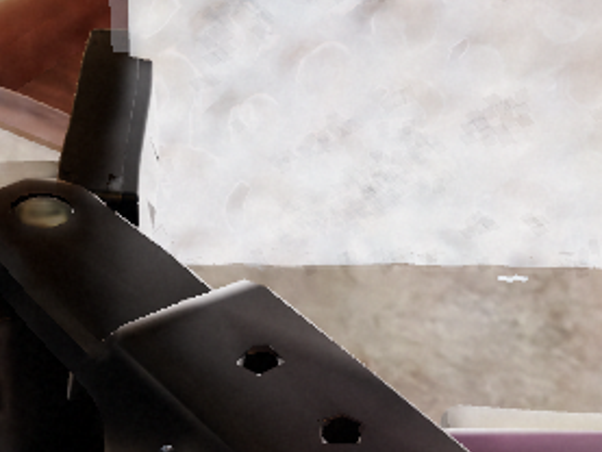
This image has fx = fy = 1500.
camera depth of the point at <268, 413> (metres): 0.093
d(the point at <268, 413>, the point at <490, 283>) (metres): 0.218
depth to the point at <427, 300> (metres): 0.313
